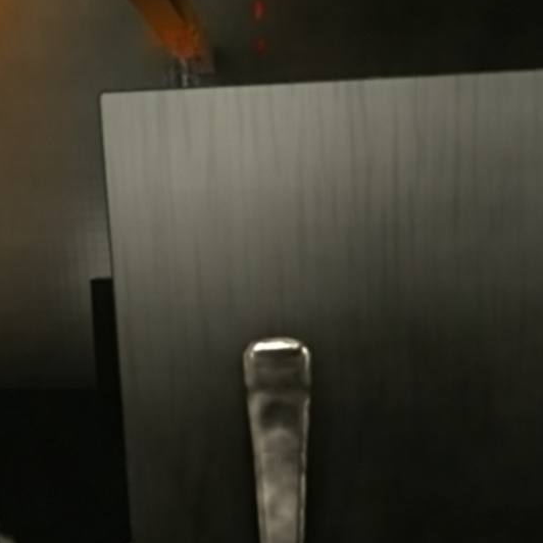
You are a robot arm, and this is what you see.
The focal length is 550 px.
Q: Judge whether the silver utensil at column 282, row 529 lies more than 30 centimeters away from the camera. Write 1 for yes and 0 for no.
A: 0
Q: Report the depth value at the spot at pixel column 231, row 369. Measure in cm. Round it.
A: Close to 14 centimeters.
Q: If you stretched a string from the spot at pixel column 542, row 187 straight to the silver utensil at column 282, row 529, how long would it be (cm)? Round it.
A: Straight line: 11 centimeters.
